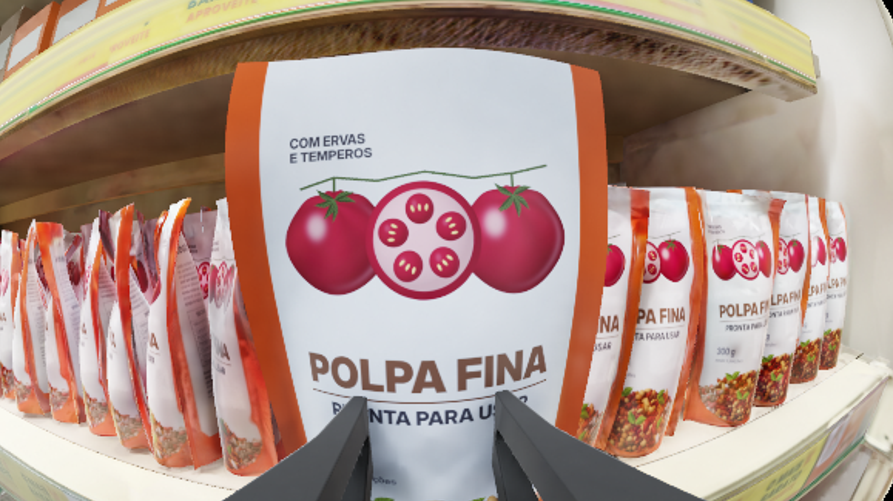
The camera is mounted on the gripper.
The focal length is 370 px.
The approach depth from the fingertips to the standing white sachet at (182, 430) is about 0.049 m.
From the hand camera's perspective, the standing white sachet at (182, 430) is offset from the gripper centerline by 0.090 m down.
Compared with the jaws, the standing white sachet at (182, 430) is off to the left.
